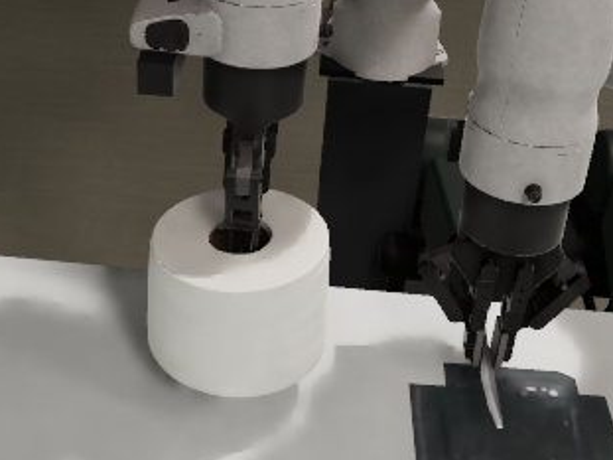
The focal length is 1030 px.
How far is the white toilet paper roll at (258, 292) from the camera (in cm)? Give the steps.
Physical size: about 13.4 cm
Opposite edges: (147, 292), (328, 292)
Apparent size = 328 - 147 = 181 px
Depth = focal length * physical size / apparent size = 1030 * 13.4 / 181 = 76.3 cm
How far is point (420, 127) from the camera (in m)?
1.441
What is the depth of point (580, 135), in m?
0.688
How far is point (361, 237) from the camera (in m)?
1.550
